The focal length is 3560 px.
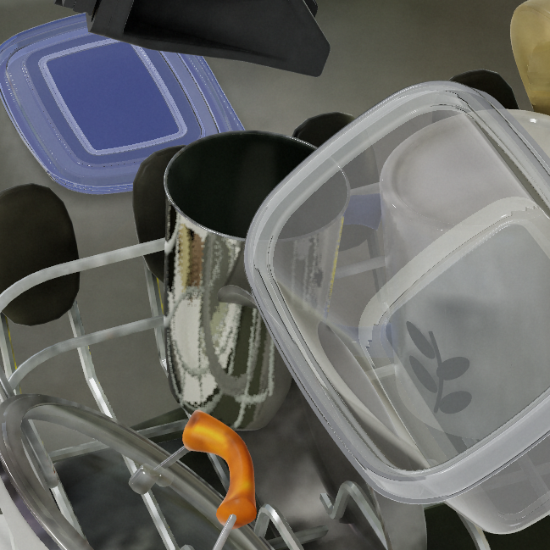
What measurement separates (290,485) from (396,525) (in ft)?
0.38

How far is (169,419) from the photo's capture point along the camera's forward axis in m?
1.43

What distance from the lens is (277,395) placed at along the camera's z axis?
132.3cm

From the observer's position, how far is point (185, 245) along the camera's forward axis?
128.6 cm

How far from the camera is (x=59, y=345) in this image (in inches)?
53.12

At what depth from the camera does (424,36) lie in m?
2.06

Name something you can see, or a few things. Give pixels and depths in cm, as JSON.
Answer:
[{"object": "glass pot lid", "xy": [150, 524], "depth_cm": 121.4}, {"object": "dish drying rack", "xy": [18, 226], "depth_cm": 135.4}]

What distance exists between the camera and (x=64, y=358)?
72.87 inches

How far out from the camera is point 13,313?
1.36 meters

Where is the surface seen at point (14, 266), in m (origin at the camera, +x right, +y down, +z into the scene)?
(-0.099, -0.003, 1.359)

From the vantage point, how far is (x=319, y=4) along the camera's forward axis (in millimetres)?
2087

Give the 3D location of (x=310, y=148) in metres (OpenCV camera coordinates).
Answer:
(0.013, -0.047, 1.317)
